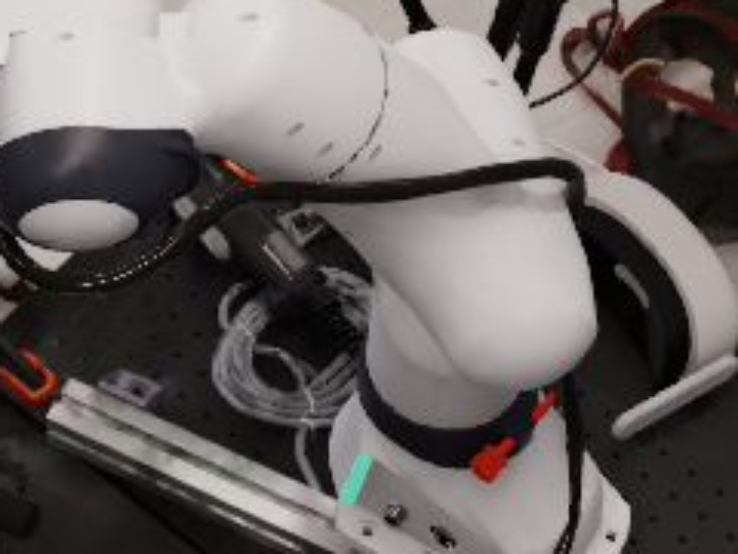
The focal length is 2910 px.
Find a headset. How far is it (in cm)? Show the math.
Pixel: (662, 272)
Edge pixels: (643, 182), (682, 404)
Size in pixels = √((682 - 643)² + (404 - 182)²) = 225 px
Physical size ≈ 17.6 cm
Distance from the camera = focal length × physical size / size in pixels = 2910 × 17.6 / 225 = 227.6 cm
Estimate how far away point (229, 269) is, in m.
2.307
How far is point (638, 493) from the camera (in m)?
2.178
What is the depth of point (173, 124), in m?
1.655
